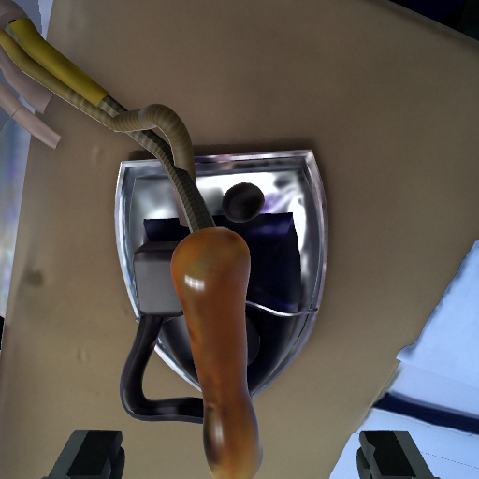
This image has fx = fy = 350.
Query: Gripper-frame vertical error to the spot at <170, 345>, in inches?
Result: down 1.6 inches
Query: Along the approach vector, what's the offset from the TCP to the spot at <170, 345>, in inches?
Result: 4.4 inches
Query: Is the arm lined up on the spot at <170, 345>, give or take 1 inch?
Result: no
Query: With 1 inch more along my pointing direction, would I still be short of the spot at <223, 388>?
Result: yes
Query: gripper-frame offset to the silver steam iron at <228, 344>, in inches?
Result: left 0.2 inches, up 0.3 inches, forward 1.8 inches
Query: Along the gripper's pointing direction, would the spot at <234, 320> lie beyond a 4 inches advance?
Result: no
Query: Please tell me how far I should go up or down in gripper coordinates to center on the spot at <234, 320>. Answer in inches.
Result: up 0.8 inches
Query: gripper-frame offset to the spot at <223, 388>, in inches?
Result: left 0.3 inches, down 0.9 inches, forward 1.9 inches
